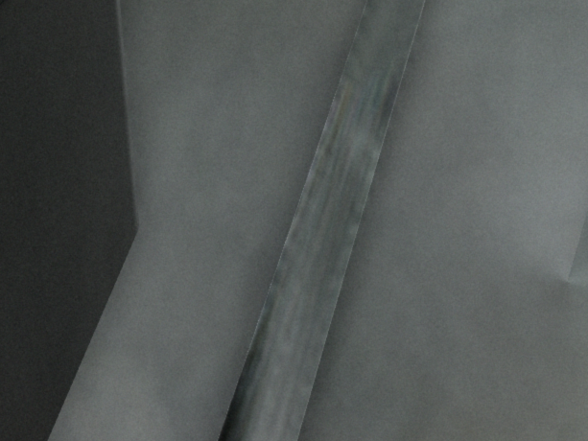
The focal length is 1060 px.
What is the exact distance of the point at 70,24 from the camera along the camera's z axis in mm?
75

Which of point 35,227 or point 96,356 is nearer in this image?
point 35,227

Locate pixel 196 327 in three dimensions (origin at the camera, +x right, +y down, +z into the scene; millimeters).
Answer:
(-12, 13, 128)

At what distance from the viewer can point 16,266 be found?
0.07 metres

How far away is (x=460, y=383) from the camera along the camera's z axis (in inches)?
5.05

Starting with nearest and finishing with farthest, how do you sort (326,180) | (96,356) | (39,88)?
(39,88), (326,180), (96,356)

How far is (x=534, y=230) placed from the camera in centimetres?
13.2

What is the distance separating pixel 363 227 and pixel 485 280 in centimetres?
1.7

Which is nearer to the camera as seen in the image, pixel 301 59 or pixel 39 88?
pixel 39 88

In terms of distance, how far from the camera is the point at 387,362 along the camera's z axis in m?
0.13

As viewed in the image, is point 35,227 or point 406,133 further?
point 406,133

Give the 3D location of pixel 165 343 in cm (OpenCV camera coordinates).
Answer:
(-1.5, 1.5, 12.7)

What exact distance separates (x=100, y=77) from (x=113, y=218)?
0.01 m

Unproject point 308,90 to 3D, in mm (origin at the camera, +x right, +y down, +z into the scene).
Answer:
(2, -16, 134)

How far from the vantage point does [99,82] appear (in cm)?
8.3

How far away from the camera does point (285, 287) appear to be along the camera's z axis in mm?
98

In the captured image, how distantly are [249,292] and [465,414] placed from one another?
3.0cm

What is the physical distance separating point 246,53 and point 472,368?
4.8 cm

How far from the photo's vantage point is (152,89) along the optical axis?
130mm

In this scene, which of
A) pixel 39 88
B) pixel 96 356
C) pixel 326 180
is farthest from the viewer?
pixel 96 356

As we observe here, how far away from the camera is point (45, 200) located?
0.233ft

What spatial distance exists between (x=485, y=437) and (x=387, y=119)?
46 mm
